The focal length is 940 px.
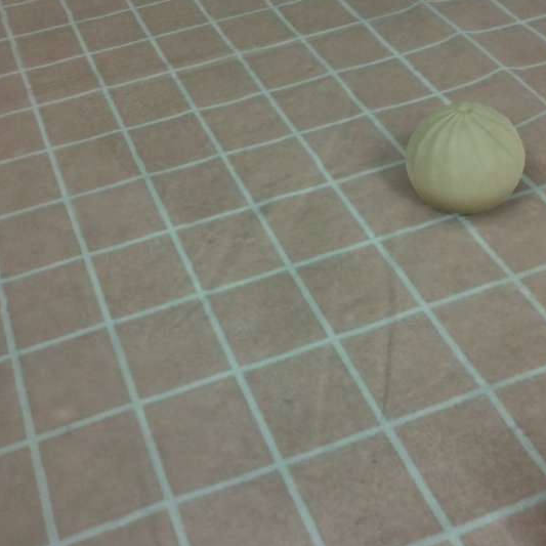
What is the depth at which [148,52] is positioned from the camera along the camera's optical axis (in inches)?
21.85

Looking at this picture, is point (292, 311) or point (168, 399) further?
point (292, 311)

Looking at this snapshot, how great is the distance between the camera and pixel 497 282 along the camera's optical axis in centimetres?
37.4

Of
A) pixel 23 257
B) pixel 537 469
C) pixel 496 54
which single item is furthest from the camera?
pixel 496 54

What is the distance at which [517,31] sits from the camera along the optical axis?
529 millimetres

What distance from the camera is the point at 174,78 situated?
528 millimetres

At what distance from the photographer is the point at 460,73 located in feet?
1.639

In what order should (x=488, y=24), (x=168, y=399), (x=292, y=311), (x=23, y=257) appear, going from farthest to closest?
(x=488, y=24)
(x=23, y=257)
(x=292, y=311)
(x=168, y=399)

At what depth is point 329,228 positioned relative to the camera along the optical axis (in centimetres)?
41.2

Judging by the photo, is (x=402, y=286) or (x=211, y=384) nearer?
(x=211, y=384)

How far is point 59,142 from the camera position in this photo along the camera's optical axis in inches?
19.25

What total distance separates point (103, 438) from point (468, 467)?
128 millimetres

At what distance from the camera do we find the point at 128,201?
0.442m

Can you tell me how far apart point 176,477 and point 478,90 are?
0.272 metres

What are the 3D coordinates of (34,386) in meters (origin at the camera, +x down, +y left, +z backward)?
(0.043, 0.091, -0.358)

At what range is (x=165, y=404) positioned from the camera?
344 mm

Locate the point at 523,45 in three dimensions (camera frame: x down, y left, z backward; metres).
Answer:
(-0.125, -0.138, -0.516)

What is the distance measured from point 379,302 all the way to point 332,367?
0.039m

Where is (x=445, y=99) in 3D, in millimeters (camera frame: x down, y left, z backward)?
(-89, -89, -482)

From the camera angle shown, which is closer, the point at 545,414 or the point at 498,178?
the point at 545,414

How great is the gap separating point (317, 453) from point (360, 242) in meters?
0.114

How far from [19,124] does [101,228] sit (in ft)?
0.374

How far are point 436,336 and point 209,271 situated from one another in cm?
10.2
